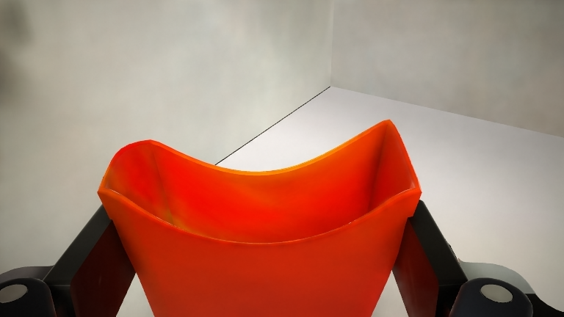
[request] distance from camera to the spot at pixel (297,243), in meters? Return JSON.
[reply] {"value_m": 0.119}
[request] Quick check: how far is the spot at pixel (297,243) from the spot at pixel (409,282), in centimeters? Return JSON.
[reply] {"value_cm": 2.8}
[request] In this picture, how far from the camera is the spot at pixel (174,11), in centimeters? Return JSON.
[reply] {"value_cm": 21.7}
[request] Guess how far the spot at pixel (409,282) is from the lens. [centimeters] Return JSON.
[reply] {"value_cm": 11.1}
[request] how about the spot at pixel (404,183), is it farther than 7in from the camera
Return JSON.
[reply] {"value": false}
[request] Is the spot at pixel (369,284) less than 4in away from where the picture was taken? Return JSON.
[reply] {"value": false}
